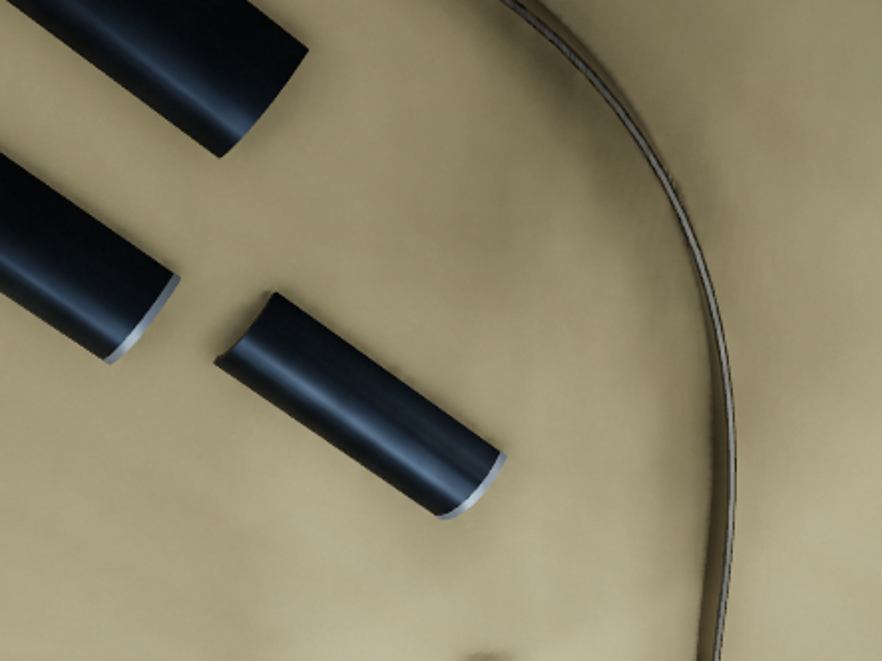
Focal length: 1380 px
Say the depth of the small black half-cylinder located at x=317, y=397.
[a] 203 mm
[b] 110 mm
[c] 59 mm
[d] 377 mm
[b] 110 mm
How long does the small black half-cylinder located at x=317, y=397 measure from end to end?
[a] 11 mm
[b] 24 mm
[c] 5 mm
[b] 24 mm
